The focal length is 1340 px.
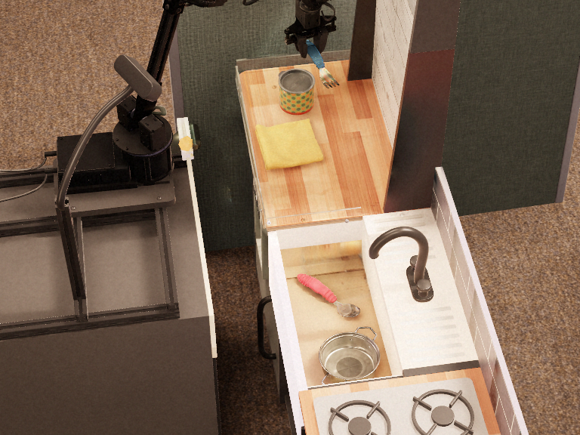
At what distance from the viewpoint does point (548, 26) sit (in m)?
2.62

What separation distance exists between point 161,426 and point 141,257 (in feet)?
1.09

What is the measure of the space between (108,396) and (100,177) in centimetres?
37.5

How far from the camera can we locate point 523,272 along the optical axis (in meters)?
2.85

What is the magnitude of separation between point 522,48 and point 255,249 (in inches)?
26.81

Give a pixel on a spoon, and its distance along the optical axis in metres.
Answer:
(350, 310), 2.240 metres

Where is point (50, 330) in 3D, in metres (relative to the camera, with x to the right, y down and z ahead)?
(-0.381, 0.180, 2.134)

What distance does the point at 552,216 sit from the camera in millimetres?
2956

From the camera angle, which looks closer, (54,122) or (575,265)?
(575,265)

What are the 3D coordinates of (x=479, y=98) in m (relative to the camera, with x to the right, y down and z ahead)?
(0.385, -0.242, 2.725)

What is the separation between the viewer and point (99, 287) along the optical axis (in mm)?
2202

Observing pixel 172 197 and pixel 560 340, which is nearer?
pixel 172 197

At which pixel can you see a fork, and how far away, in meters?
(312,49), 2.405 meters

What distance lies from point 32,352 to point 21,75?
1270 millimetres

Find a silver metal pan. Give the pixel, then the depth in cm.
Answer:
(362, 363), 215.7 cm

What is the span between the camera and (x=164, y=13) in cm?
211.2

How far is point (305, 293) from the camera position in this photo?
7.434 feet

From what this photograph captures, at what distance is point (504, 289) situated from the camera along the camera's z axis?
9.244 feet

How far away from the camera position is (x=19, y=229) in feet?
7.43

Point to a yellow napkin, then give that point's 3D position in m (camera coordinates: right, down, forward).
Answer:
(294, 137), at (0.007, -0.142, 2.359)

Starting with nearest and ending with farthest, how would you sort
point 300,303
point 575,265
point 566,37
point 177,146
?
point 300,303, point 177,146, point 566,37, point 575,265
